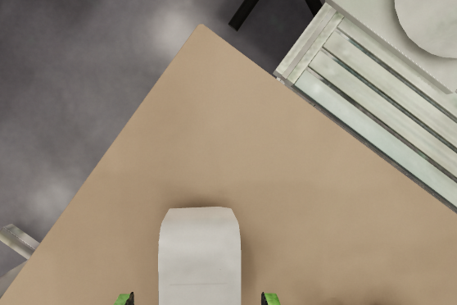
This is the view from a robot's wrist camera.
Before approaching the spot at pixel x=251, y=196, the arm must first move 0.038 metres to the right and 0.057 metres up.
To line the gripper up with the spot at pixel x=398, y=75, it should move 0.241 metres to the right and 0.185 metres up.
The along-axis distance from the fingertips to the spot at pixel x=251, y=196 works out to 0.047 metres.
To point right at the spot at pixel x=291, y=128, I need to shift 0.069 metres to the right and 0.110 metres up.
